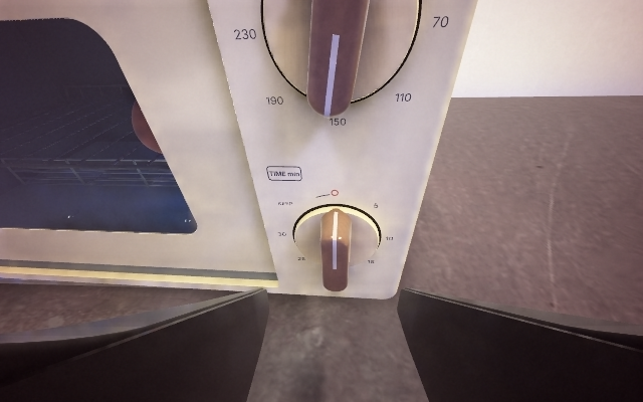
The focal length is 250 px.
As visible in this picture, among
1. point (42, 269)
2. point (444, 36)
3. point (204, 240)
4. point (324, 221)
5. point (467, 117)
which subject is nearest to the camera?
point (444, 36)

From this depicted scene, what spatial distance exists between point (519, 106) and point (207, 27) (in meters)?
0.543

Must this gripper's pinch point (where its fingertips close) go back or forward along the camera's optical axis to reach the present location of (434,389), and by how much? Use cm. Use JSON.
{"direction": "back", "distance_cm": 2.7}

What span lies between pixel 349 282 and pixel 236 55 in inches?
4.30

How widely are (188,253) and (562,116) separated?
54.9cm

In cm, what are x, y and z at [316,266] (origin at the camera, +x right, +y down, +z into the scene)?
(-0.2, 3.3, 12.3)

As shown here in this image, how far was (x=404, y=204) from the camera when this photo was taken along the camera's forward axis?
3.70 inches

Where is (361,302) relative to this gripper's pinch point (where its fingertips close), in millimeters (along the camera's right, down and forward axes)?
(22, 31, 73)

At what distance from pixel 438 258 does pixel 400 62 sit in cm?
16.6

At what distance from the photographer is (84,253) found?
0.141 metres

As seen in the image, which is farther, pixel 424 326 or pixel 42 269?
pixel 42 269

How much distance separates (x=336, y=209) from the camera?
95 mm

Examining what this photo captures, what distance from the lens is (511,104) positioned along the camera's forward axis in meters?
0.446

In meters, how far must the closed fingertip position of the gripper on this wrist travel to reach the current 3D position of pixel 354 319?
0.076

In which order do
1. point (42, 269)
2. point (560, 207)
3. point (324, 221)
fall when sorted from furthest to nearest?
1. point (560, 207)
2. point (42, 269)
3. point (324, 221)

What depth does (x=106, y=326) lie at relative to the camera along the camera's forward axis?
33 mm

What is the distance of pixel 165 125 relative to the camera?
0.087 m

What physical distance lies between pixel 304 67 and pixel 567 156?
0.382 meters

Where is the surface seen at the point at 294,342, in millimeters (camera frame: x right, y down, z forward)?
(-16, 84, 147)

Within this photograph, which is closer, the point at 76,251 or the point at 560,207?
the point at 76,251

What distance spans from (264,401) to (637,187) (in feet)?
1.260

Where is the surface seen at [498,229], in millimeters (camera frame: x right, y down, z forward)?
(151, 24, 211)

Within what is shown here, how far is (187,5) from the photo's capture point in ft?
0.213

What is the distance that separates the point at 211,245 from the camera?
0.127 metres

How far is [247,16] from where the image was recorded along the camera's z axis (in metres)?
0.061

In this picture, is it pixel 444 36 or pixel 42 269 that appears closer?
pixel 444 36

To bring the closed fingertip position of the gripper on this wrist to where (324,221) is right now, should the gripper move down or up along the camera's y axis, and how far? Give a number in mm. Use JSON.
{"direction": "up", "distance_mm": 29}
